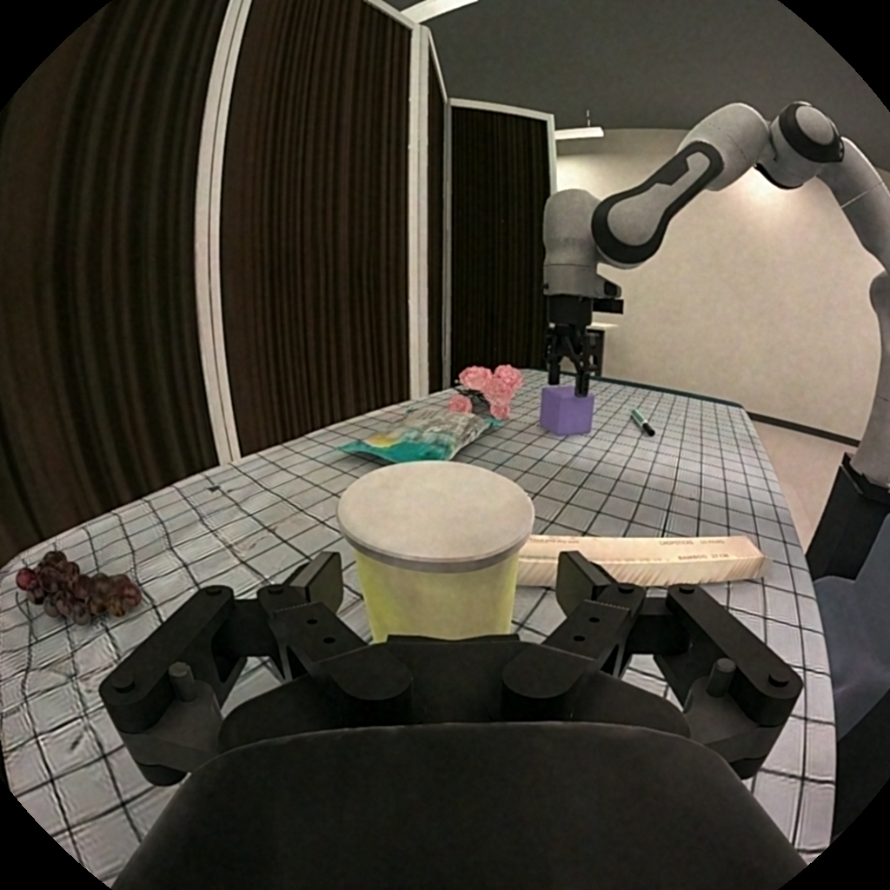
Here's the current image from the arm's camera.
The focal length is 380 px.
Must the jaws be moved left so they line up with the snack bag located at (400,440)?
Yep
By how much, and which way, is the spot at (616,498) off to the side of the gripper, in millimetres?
Right: 201 mm
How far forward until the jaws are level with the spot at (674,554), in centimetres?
Approximately 12.3 cm
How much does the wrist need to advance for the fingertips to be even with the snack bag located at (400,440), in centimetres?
Approximately 36.8 cm
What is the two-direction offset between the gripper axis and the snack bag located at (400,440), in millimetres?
Left: 62 mm, then up: 35 mm
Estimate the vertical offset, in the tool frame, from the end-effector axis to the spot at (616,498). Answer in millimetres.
Down: 29 mm
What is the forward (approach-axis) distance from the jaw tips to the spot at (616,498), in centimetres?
Approximately 27.0 cm
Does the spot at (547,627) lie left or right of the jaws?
Right
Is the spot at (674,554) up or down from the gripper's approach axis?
Down
